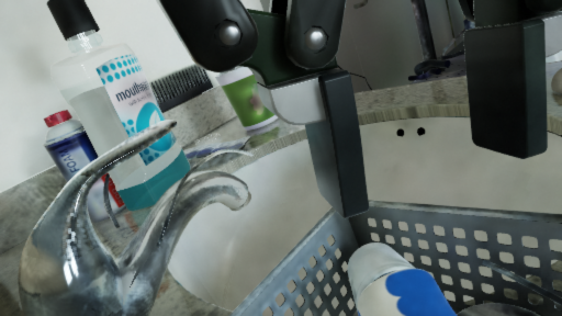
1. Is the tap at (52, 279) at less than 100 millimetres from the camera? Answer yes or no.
no
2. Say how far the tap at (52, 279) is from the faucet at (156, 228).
63 millimetres
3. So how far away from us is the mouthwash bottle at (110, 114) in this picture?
443 millimetres
